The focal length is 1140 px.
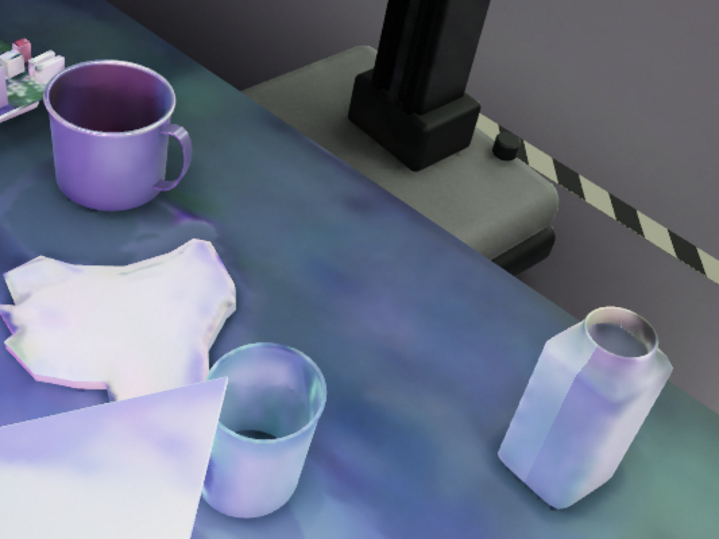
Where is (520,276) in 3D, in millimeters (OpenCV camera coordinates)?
(264, 12, 1869)

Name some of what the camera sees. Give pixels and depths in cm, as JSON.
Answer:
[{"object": "cup", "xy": [119, 156], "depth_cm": 71.7}, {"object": "white cloth", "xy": [116, 346], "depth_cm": 65.4}, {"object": "square bottle", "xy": [607, 372], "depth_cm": 57.8}]

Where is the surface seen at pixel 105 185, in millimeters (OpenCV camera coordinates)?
(-164, -54, 733)

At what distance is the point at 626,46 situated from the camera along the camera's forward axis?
2.432 metres

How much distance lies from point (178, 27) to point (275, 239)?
60.63 inches

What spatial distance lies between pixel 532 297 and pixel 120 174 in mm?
283

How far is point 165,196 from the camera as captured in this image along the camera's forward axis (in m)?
0.776

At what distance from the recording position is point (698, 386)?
176.1cm

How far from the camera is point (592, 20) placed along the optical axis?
248.4cm

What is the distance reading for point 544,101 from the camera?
2235mm

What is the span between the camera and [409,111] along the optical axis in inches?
65.01

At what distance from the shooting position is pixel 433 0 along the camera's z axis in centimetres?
152.5

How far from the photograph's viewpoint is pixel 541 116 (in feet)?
7.212

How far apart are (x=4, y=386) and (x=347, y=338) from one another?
0.206m

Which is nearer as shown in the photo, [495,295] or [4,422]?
[4,422]

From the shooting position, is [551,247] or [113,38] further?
[551,247]

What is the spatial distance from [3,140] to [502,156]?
107.4cm

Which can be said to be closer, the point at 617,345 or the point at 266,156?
the point at 617,345
